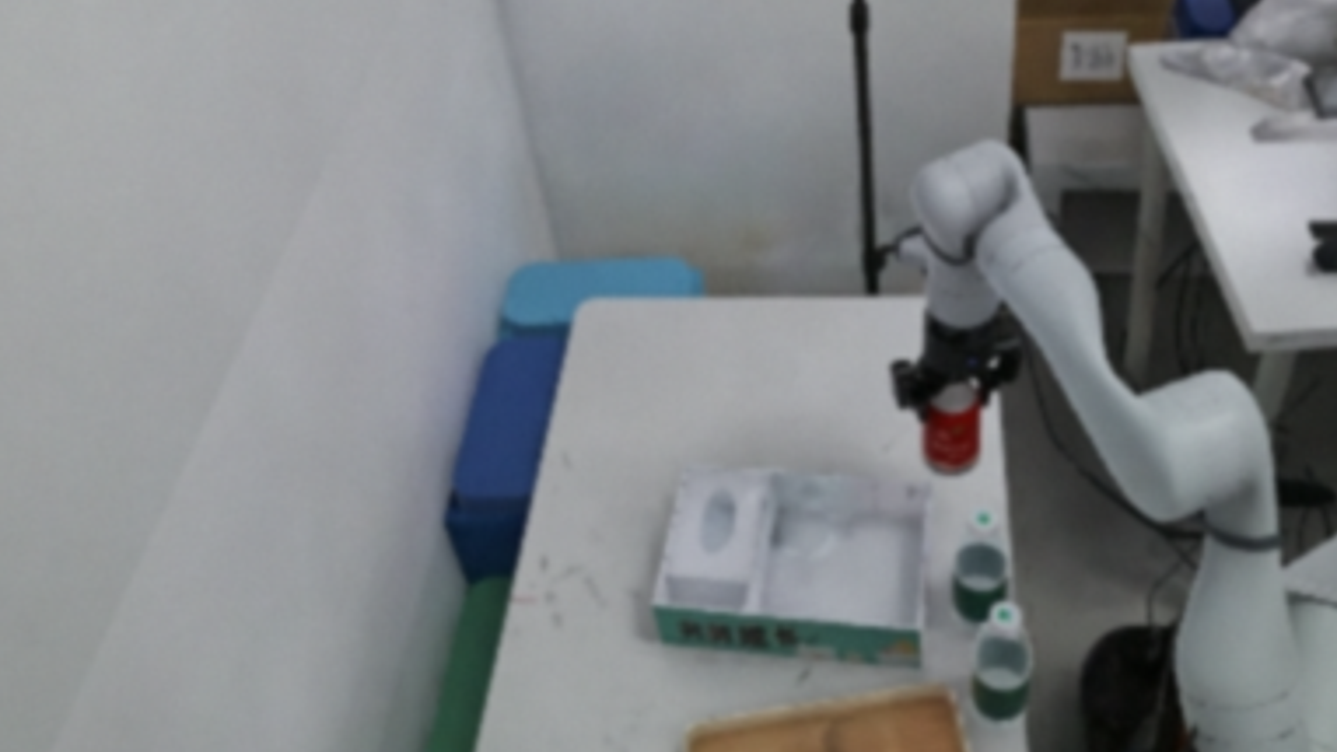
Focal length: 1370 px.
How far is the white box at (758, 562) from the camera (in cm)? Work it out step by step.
Actual size: about 31.0 cm
Edge pixels: (665, 555), (926, 575)
Size in the image = sqrt((926 - 665)^2 + (575 - 555)^2) = 262 px
Distance = focal length * actual size / size in the image = 1370 * 31.0 / 262 = 162.1 cm
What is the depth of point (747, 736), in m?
1.479
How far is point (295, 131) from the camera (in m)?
1.401
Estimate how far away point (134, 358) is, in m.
1.101
